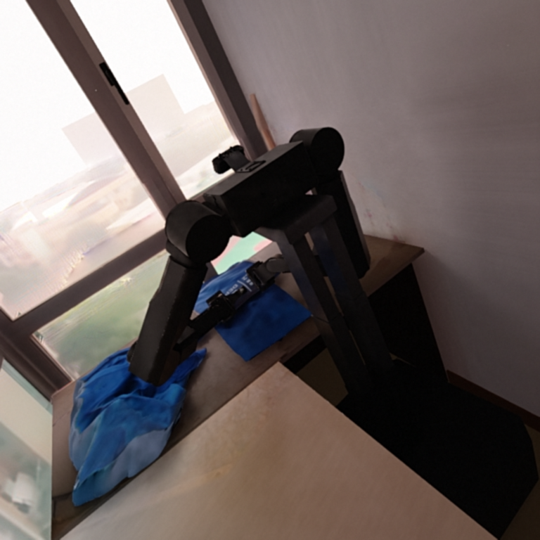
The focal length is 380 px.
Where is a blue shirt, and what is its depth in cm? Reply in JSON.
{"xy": [261, 320], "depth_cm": 135.2}
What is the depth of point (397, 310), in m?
1.674
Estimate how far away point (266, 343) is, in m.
1.238
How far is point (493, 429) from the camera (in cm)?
122.5
